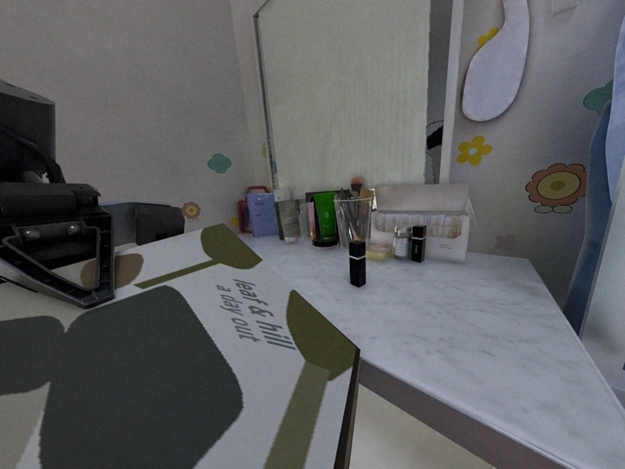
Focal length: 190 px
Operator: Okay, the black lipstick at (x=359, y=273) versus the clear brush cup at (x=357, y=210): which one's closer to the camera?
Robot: black lipstick
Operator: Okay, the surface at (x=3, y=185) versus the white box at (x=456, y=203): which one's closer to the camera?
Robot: surface at (x=3, y=185)
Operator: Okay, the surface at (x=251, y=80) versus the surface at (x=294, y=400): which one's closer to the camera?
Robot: surface at (x=294, y=400)
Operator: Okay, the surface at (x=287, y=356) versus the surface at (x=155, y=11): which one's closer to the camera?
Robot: surface at (x=287, y=356)
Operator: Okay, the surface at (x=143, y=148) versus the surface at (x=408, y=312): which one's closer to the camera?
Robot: surface at (x=408, y=312)
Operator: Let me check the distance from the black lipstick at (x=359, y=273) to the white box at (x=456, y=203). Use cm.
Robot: 26.4
